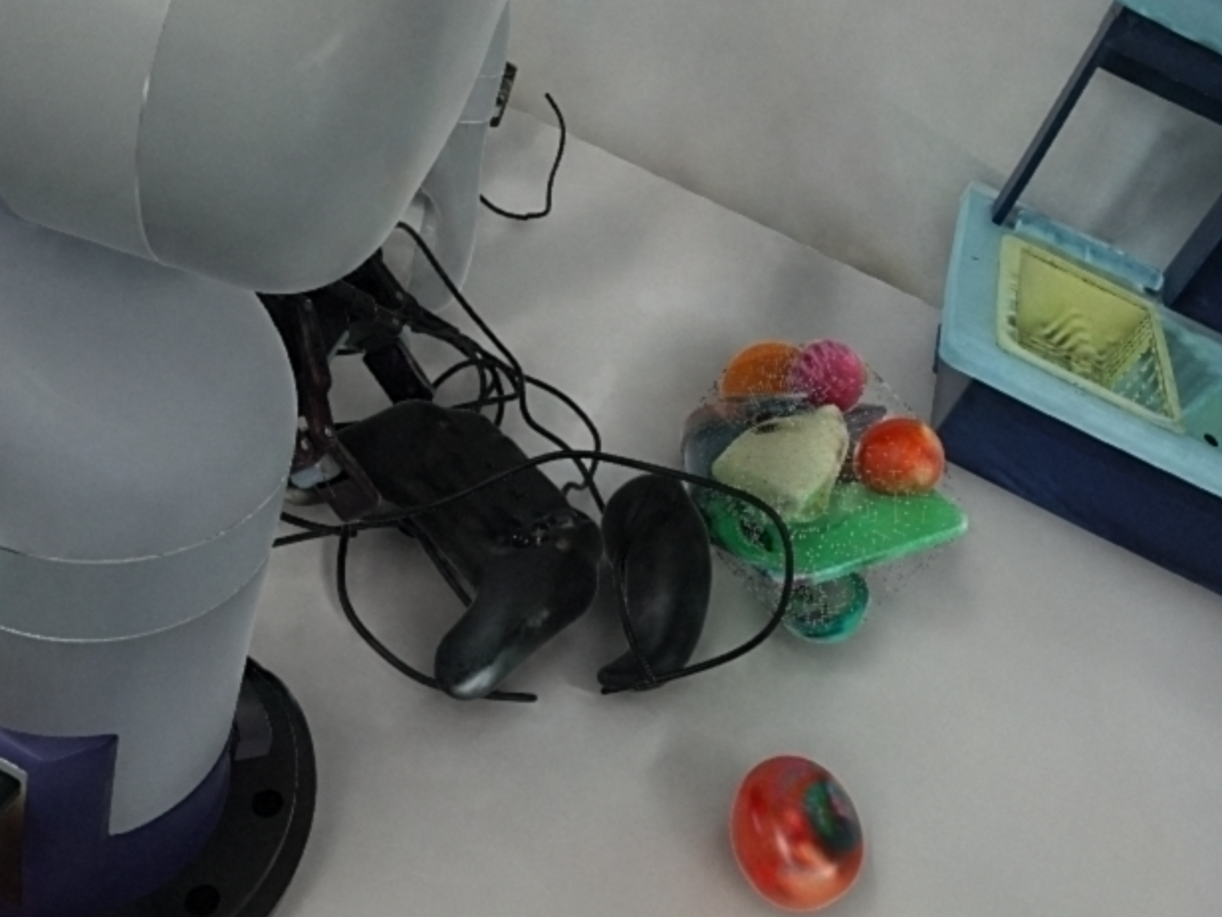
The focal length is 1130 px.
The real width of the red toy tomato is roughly 5.3cm.
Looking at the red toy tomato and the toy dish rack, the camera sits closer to the red toy tomato.
